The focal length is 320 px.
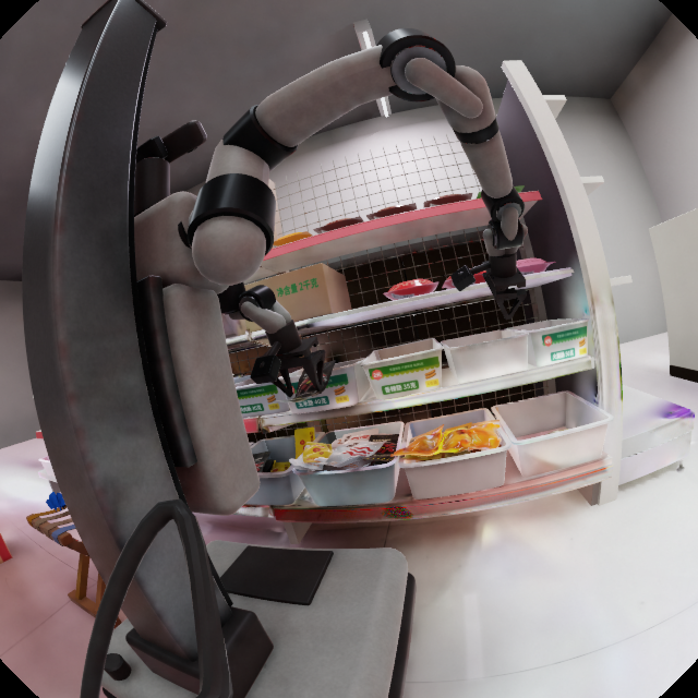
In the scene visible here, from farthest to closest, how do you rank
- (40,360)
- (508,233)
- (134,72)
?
(508,233) > (134,72) > (40,360)

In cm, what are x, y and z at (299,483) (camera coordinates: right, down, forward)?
(-14.0, 38.0, 84.7)

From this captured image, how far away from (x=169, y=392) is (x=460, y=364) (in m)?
0.623

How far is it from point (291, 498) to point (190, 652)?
0.588 meters

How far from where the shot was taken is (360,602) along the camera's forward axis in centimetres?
38.9

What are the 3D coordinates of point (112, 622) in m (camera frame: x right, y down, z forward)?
(-0.198, 0.229, 0.146)

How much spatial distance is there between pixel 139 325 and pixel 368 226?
698mm

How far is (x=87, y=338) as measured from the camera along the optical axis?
0.223 m

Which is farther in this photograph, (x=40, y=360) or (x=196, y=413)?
(x=196, y=413)

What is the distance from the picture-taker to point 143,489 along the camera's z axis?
0.249 metres

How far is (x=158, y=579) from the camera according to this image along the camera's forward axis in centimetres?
22.2

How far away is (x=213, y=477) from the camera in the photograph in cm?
32.6

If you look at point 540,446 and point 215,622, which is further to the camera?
point 540,446

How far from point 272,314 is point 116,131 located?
0.385 m

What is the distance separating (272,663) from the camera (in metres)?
0.273

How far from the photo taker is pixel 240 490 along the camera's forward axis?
35.2 cm

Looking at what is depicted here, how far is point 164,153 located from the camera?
36.3cm
